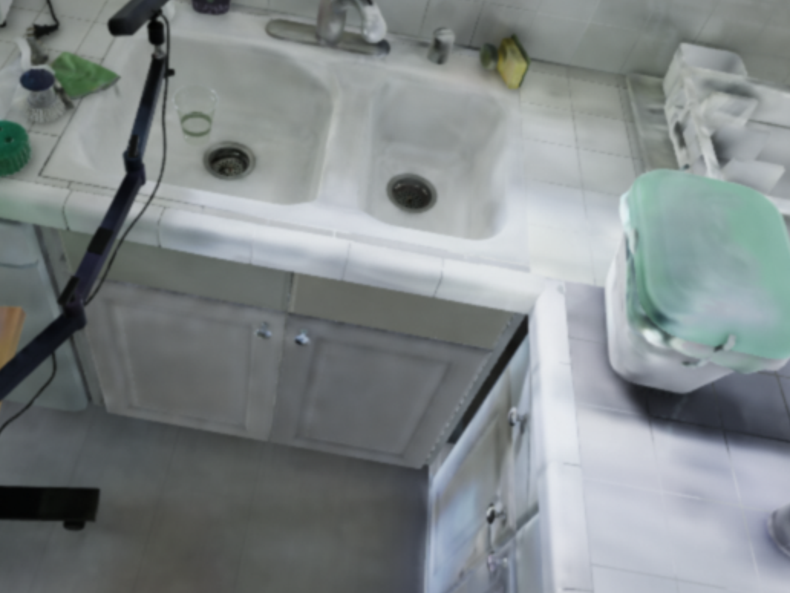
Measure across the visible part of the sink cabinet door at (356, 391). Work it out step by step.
Real size ≈ 38.7 cm
Edge pixels: (278, 377), (455, 409)
Size in the image = √((455 − 278)² + (409 − 377)²) = 180 px
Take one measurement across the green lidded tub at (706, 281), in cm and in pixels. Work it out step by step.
Real size ≈ 30.0 cm
Edge pixels: (669, 170), (720, 378)
Size in the image = √((720 − 669)² + (378 − 170)²) = 214 px
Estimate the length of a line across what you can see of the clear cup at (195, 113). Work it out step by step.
Real size ≈ 12.9 cm
Edge pixels: (195, 84), (195, 145)
Size in the image = 145 − 84 = 61 px
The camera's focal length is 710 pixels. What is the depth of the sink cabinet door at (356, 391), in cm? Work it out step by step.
Depth = focal length × real size ÷ size in the image = 710 × 38.7 ÷ 180 = 152.7 cm
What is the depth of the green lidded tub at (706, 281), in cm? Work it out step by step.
Depth = focal length × real size ÷ size in the image = 710 × 30.0 ÷ 214 = 99.5 cm
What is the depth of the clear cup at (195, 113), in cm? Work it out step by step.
Depth = focal length × real size ÷ size in the image = 710 × 12.9 ÷ 61 = 150.1 cm
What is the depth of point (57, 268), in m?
1.357
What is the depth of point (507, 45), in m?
1.484
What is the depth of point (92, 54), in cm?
140.1
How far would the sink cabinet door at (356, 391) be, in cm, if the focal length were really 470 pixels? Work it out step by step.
Depth = focal length × real size ÷ size in the image = 470 × 38.7 ÷ 180 = 101.0 cm
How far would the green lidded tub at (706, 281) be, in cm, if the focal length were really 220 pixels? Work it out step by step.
Depth = focal length × real size ÷ size in the image = 220 × 30.0 ÷ 214 = 30.8 cm
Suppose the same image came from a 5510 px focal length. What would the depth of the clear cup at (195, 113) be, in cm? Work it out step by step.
Depth = focal length × real size ÷ size in the image = 5510 × 12.9 ÷ 61 = 1165.2 cm
